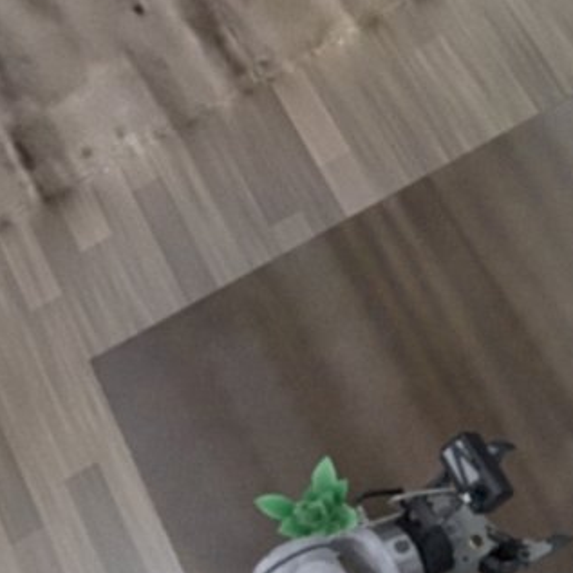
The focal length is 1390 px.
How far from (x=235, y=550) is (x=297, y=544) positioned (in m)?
0.368

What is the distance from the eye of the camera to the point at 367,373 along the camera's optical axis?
62.55 inches

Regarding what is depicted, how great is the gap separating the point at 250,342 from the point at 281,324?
42 mm

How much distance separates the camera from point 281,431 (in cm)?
158.9

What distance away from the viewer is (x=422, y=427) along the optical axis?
1.548m

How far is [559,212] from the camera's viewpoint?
5.263ft

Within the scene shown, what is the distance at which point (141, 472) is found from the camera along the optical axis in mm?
1612

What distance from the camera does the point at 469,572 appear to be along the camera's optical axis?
48.58 inches

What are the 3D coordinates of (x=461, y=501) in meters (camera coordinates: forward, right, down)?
(1.182, 0.150, 0.185)

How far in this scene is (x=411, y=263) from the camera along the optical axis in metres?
1.627

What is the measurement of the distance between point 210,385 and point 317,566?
49.4cm

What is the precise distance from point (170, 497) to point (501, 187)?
1.732 feet

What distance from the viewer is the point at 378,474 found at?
154.0 cm

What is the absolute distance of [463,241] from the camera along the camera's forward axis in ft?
5.317

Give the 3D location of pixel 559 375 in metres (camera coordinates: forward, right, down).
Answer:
(1.531, 0.303, 0.098)

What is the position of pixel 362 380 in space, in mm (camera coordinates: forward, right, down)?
(1587, 87, 107)
